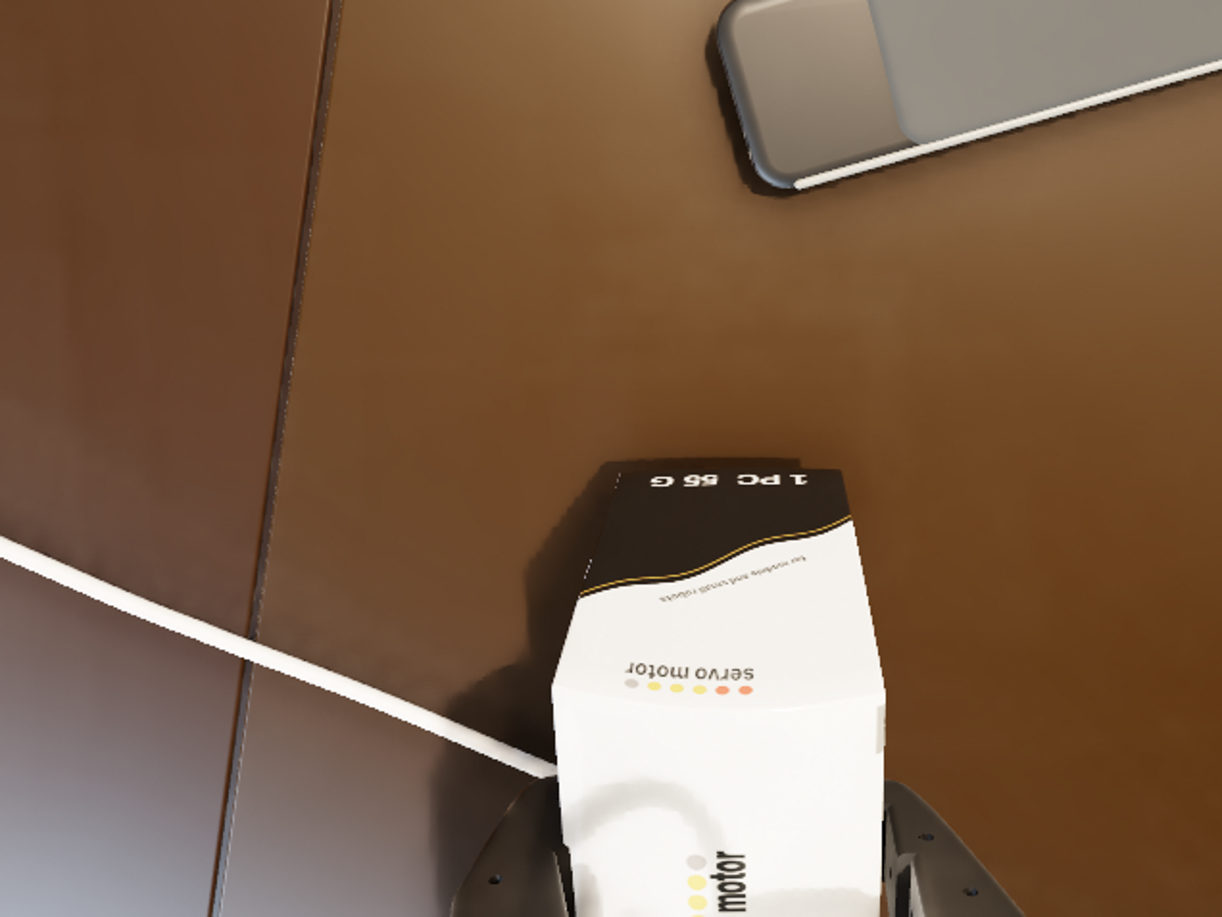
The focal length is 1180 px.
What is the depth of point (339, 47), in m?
0.192
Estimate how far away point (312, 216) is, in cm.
20.1
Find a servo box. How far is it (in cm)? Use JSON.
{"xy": [719, 571], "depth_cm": 15.5}
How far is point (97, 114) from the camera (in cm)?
19.5
